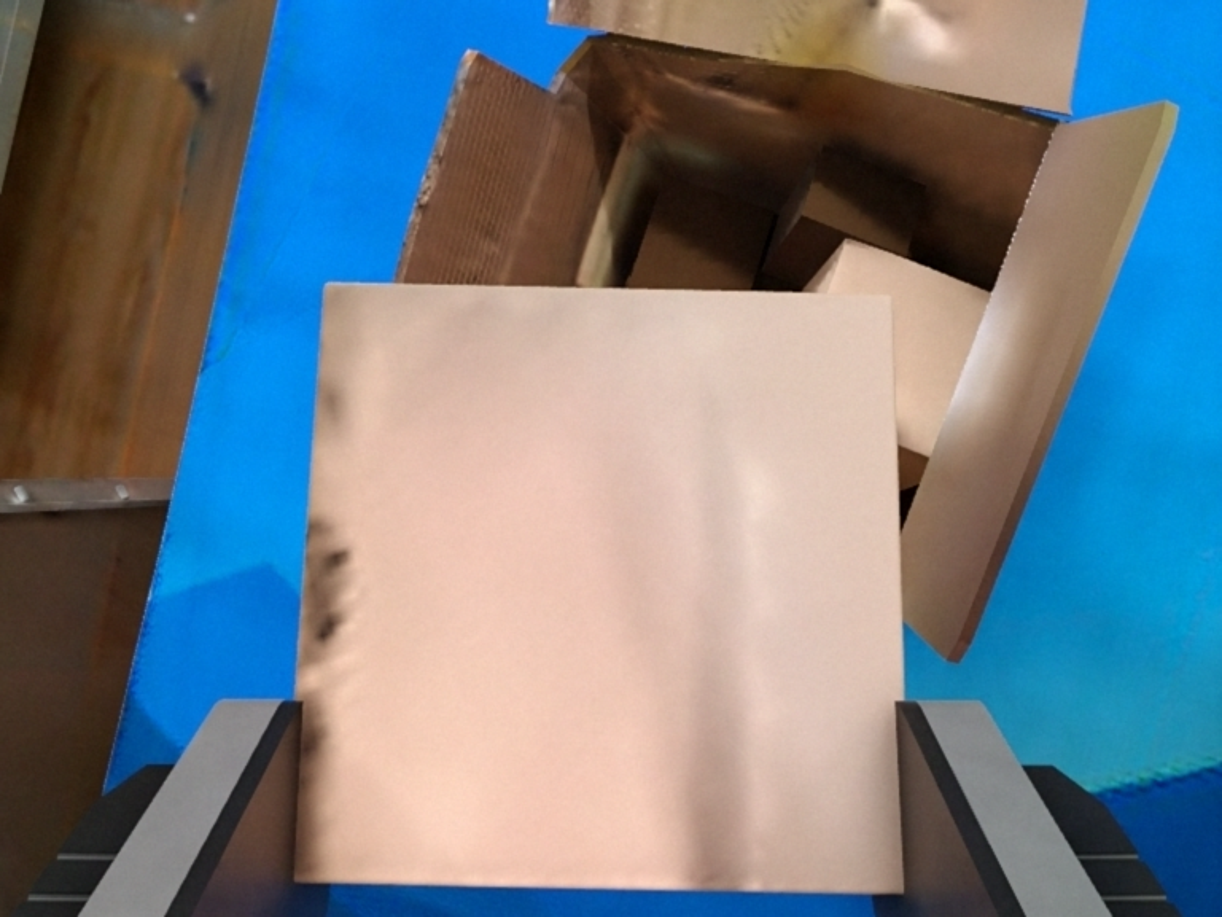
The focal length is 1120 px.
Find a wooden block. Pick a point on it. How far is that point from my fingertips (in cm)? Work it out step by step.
Where the fingertips would meet: at (599, 828), depth ≈ 9.0 cm
Wooden block: at (487, 639), depth ≈ 9.0 cm
Ahead = object depth - fingertip depth = 9.0 - 9.0 = 0.0 cm
Right of the fingertips ≈ -0.9 cm
Down from the fingertips ≈ -1.5 cm
Straight-line distance = √(ahead² + right² + down²) = √(0.0² + (-0.9)² + (-1.5)²) = 1.7 cm
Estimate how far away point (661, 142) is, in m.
0.35
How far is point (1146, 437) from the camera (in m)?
0.35
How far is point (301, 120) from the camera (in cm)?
47.6
